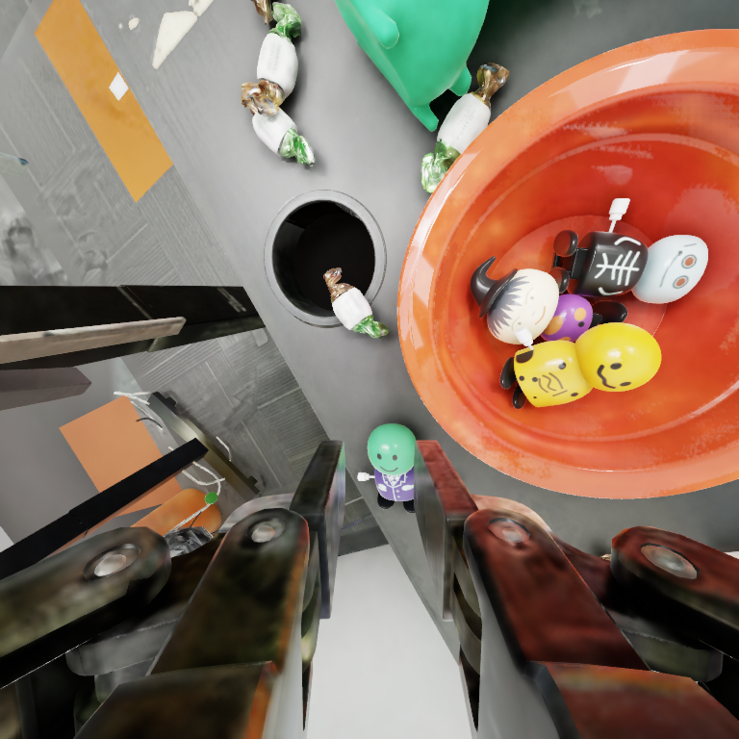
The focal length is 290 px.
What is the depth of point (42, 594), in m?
0.033
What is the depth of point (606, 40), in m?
0.134
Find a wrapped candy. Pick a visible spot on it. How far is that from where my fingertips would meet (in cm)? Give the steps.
Where the fingertips would meet: pixel (379, 474), depth ≈ 8.8 cm
Wrapped candy: pixel (281, 79), depth ≈ 16.0 cm
Forward = object depth - fingertip depth = 16.0 - 8.8 = 7.2 cm
Right of the fingertips ≈ -5.1 cm
Down from the fingertips ≈ -19.0 cm
Total distance = √(forward² + right² + down²) = √(7.2² + (-5.1)² + (-19.0)²) = 20.9 cm
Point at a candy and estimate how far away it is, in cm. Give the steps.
Location: (290, 145)
Edges: (260, 140), (287, 115)
Size in the image = √((287 - 260)² + (140 - 115)²) = 37 px
True size ≈ 2.1 cm
Distance = focal length × true size / size in the image = 290 × 2.1 / 37 = 16.5 cm
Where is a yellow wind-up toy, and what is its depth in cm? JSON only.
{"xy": [595, 364], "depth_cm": 12.4}
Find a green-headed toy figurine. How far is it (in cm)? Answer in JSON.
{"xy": [389, 444], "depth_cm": 18.4}
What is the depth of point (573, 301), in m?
0.144
